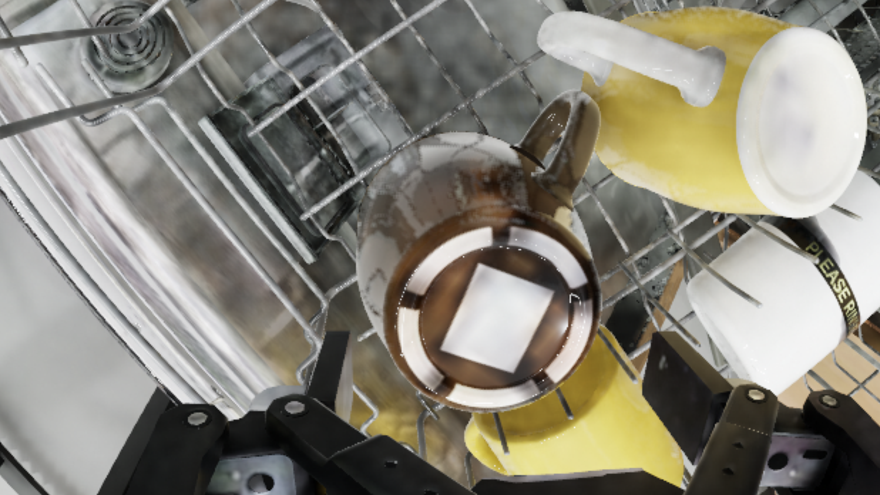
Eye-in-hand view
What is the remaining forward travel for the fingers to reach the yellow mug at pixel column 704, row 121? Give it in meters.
0.018 m

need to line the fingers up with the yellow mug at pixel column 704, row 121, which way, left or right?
right

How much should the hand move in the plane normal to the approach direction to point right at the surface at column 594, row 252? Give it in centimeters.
16.1 cm right and 8.4 cm down

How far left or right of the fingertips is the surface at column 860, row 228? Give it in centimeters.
19.7 cm right

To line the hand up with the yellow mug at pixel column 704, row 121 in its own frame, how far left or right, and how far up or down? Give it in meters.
0.069 m right and 0.067 m up

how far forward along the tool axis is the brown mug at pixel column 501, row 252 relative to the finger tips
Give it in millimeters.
12 mm

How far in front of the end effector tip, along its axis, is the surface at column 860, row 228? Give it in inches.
2.4 in

